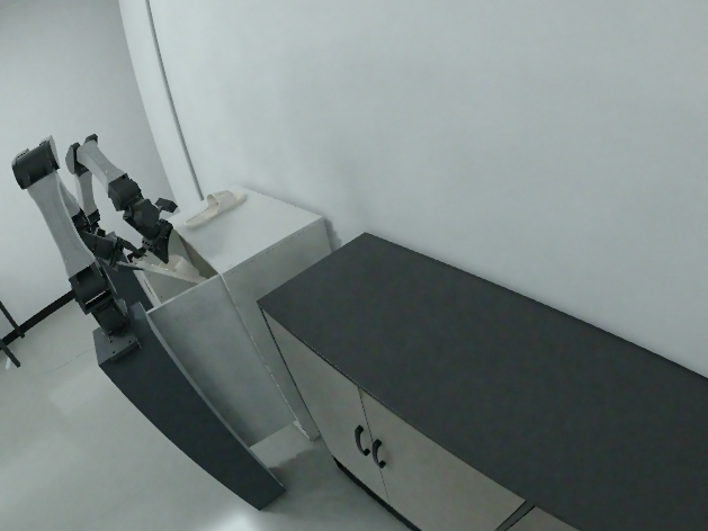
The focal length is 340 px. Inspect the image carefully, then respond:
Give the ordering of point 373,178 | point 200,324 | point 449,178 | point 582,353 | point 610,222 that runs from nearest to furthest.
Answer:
point 610,222 < point 582,353 < point 449,178 < point 373,178 < point 200,324

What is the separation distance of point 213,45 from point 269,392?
119.8 centimetres

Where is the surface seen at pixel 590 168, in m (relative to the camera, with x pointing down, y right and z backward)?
(-0.131, 0.319, -0.376)

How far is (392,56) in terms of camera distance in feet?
1.709

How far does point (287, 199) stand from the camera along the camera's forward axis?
1.077 meters

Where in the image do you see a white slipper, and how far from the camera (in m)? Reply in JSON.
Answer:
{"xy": [191, 275], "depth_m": 0.933}

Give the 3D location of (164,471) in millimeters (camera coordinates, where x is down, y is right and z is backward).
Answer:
(929, -849, -1189)

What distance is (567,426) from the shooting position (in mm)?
353

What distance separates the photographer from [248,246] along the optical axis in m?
0.866

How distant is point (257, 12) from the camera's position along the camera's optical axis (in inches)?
27.67

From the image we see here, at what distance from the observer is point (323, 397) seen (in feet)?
2.240

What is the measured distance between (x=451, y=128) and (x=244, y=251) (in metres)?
0.582

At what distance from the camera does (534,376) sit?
0.430 metres

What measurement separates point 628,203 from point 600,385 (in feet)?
0.847

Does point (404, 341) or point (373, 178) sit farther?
point (373, 178)

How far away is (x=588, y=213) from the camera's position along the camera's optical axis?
1.341 ft

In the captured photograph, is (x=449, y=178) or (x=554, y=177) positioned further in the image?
(x=449, y=178)

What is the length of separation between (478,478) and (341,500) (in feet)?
3.089
